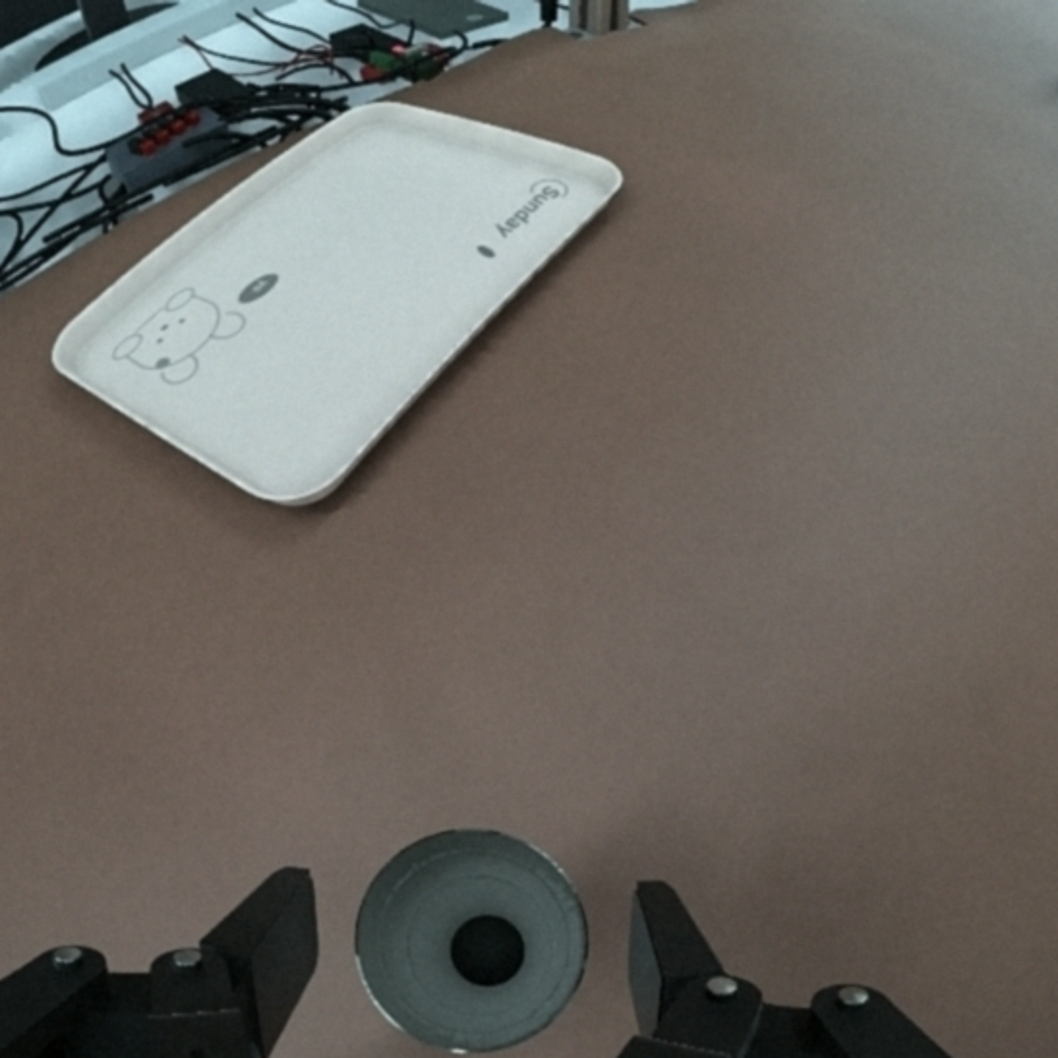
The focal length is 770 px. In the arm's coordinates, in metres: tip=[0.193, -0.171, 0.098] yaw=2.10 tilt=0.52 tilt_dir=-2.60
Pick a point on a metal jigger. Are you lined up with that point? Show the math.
Metal jigger: pixel (482, 906)
Spot straight below the gripper: (486, 924)
Offset right in the image: about -0.001 m
Offset up in the image: about 0.004 m
Image right, in the arm's axes = (cos(yaw), sin(yaw)) = (cos(2.10), sin(2.10)) = (-0.505, 0.863)
Image up, in the arm's axes = (-sin(yaw), cos(yaw)) = (-0.863, -0.505)
Move = offset right * image right + offset up * image up = -0.001 * (-0.505, 0.863) + 0.004 * (-0.863, -0.505) = (-0.003, -0.003) m
Target = tip + move = (0.193, -0.171) + (-0.003, -0.003) = (0.190, -0.174) m
Distance to move = sqrt((-0.003)^2 + (-0.003)^2) = 0.004 m
Lined up (within 0.02 m)? 0.004 < 0.02, so yes
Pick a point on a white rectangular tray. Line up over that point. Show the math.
White rectangular tray: pixel (354, 248)
Spot straight below the gripper: (486, 924)
Offset right in the image: about -0.099 m
Offset up in the image: about 0.352 m
Image right, in the arm's axes = (cos(yaw), sin(yaw)) = (cos(2.10), sin(2.10)) = (-0.505, 0.863)
Image up, in the arm's axes = (-sin(yaw), cos(yaw)) = (-0.863, -0.505)
Move = offset right * image right + offset up * image up = -0.099 * (-0.505, 0.863) + 0.352 * (-0.863, -0.505) = (-0.254, -0.263) m
Target = tip + move = (0.193, -0.171) + (-0.254, -0.263) = (-0.061, -0.434) m
Distance to move = sqrt((-0.254)^2 + (-0.263)^2) = 0.366 m
Lined up already (within 0.02 m)? 0.366 >= 0.02, so no
